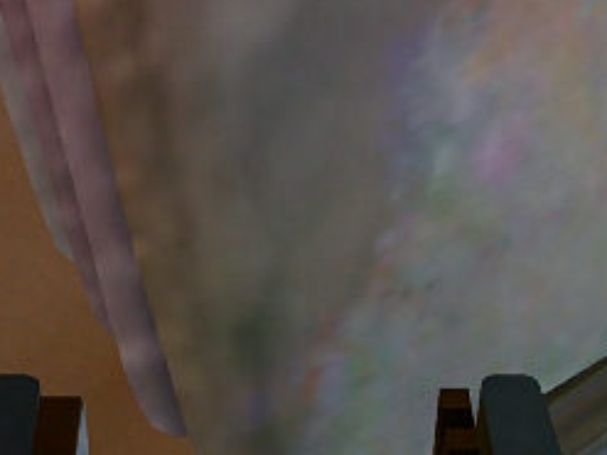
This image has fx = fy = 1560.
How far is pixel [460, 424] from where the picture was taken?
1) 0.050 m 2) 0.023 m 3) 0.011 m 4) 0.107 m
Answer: 4
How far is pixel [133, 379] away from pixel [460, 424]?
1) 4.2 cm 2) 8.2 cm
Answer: 2
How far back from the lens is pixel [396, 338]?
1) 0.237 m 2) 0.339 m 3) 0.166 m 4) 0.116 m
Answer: 3
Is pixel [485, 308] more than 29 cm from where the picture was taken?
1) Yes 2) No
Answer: 2
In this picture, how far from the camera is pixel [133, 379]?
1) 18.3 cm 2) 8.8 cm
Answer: 1
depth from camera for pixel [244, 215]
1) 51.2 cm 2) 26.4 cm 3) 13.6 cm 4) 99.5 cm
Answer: 3
